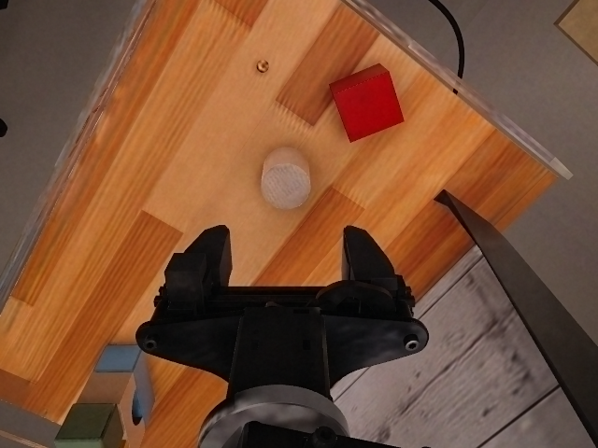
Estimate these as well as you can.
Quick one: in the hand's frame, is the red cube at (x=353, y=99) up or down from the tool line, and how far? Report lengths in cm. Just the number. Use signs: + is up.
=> 5.8
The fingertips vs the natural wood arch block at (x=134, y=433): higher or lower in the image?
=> higher
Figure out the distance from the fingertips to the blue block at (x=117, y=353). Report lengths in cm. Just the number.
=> 20.0
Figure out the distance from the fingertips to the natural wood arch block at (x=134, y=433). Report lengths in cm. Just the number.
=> 21.1
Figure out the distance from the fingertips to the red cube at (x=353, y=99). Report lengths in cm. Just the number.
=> 8.7
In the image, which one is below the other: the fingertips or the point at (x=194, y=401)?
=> the point at (x=194, y=401)
